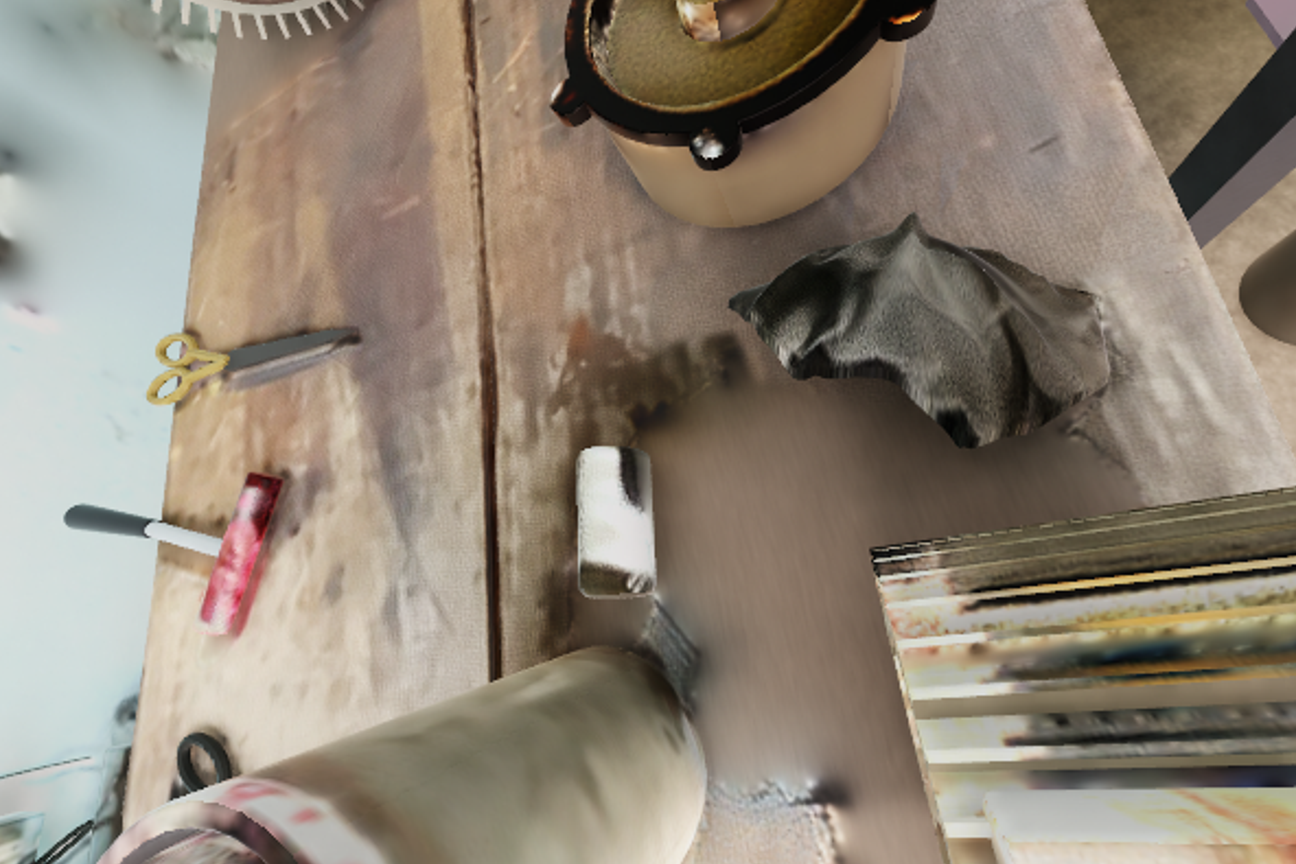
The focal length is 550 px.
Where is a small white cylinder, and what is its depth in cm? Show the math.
Pixel: (625, 497)
Edges: (617, 446), (617, 598)
Size in the image = 598 − 446 = 152 px
Physical size ≈ 8.1 cm
Distance from the camera = focal length × physical size / size in the image = 550 × 8.1 / 152 = 29.3 cm
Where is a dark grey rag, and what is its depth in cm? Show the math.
Pixel: (984, 313)
Edges: (788, 268), (1089, 394)
Size in the image = √((1089 − 788)² + (394 − 268)²) = 326 px
Physical size ≈ 14.9 cm
Distance from the camera = focal length × physical size / size in the image = 550 × 14.9 / 326 = 25.1 cm
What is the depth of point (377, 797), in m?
0.142
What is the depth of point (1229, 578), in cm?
13.2
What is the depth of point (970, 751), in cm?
12.2
